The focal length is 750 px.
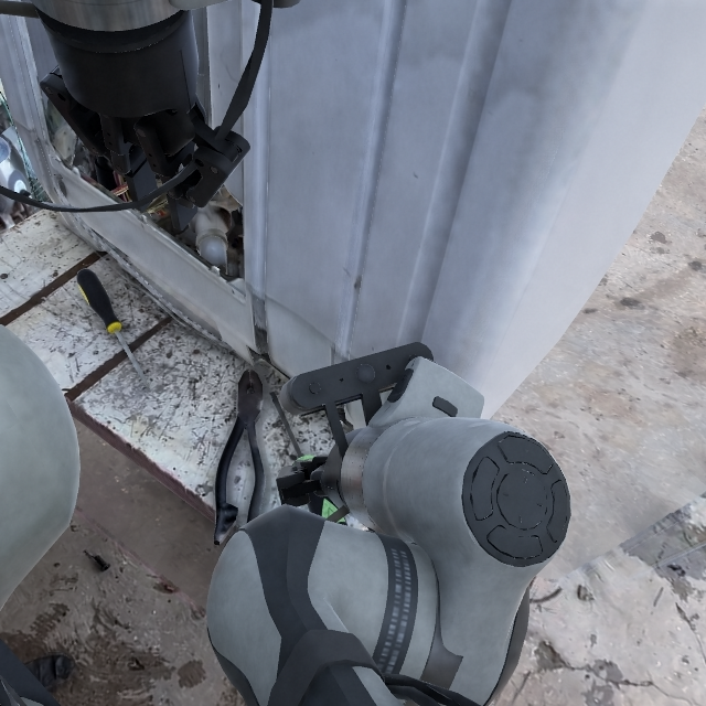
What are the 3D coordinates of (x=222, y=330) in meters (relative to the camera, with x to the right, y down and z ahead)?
(-0.157, -0.027, 0.898)

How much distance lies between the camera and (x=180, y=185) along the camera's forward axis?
1.585ft

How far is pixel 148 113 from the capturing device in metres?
0.405

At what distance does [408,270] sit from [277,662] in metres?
0.337

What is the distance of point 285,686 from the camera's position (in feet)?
1.069

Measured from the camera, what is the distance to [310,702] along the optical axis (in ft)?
1.017

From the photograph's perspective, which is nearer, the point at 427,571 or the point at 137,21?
the point at 137,21

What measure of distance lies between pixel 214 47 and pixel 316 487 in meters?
0.380

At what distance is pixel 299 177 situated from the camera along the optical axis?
61.9 centimetres

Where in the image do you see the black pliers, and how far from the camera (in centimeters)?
(246,415), 86.3 centimeters

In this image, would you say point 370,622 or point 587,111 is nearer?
point 370,622

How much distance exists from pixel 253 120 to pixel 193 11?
194 mm

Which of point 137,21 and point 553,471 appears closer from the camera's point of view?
point 137,21

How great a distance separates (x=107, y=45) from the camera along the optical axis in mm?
361

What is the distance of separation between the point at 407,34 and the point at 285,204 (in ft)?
0.702

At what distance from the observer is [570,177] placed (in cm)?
48.7

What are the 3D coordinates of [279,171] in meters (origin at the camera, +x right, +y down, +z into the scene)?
(-0.062, -0.153, 0.632)

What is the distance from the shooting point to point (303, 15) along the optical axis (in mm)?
520
